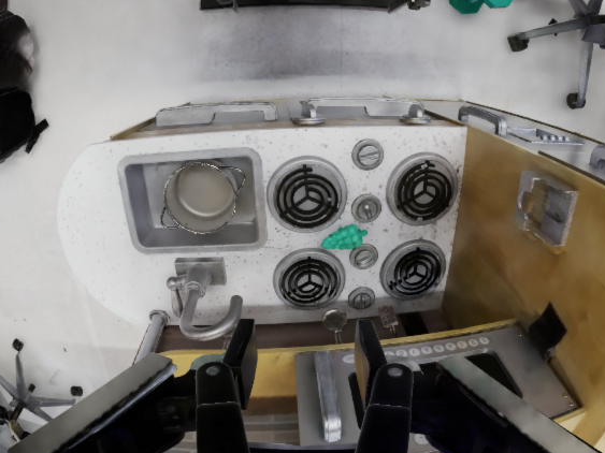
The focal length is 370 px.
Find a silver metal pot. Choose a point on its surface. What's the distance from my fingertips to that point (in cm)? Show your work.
Where the fingertips would meet: at (306, 335), depth: about 15.3 cm
Silver metal pot: at (206, 201), depth: about 66.8 cm
Forward = object depth - fingertip depth = 66.8 - 15.3 = 51.5 cm
Right of the fingertips: about -19.0 cm
Down from the fingertips: about -6.4 cm
Straight-line distance = sqrt(forward^2 + right^2 + down^2) = sqrt(51.5^2 + (-19.0)^2 + (-6.4)^2) = 55.3 cm
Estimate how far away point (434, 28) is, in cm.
103.7
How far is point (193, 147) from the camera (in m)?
0.567
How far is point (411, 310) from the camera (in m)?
0.722
